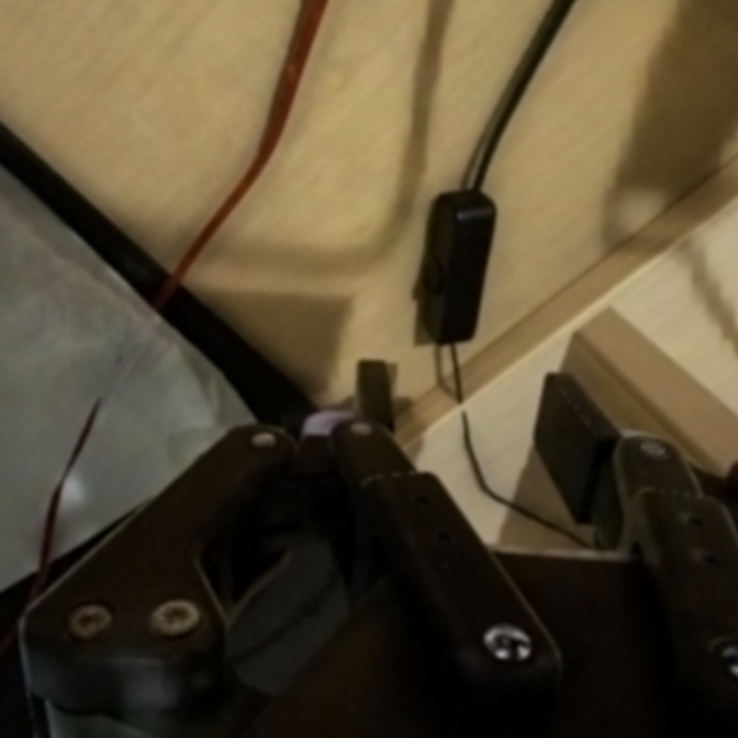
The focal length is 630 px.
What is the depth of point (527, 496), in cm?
32.8
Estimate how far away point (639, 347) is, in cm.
23.8
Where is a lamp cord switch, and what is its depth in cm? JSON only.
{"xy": [452, 289], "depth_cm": 22.4}
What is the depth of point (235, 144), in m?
0.192
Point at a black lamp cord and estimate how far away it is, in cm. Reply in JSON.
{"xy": [562, 11], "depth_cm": 18.6}
